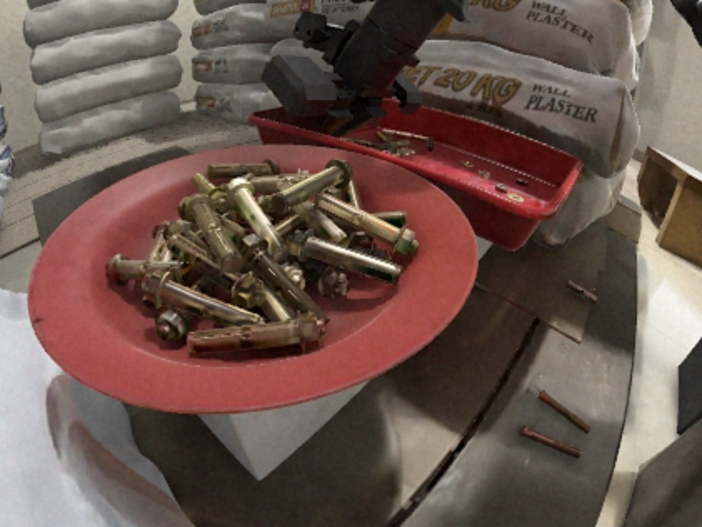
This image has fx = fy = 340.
<question>Looking at this photo, what's the depth of the anchor bolt near (245, 197)?
Options: 0.076 m | 0.167 m</question>
<answer>0.167 m</answer>
<question>How long would a straight line from the anchor bolt near (245, 197) to the spot at (92, 422) be?
Options: 0.150 m | 0.094 m</question>
<answer>0.150 m</answer>
<question>Depth to the spot at (504, 202), please.
Options: 0.027 m | 0.097 m | 0.183 m | 0.051 m</question>
<answer>0.183 m</answer>
